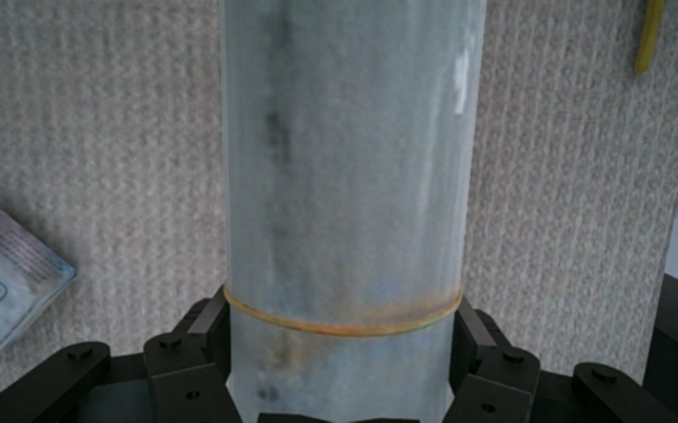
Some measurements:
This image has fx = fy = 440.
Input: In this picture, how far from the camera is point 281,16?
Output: 10.0 centimeters
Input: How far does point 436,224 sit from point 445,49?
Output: 4.3 centimeters
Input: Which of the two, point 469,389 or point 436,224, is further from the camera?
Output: point 436,224
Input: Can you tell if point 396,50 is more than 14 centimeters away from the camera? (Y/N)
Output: N
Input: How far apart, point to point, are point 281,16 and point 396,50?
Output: 2.7 centimeters
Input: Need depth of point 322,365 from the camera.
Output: 11.6 centimeters
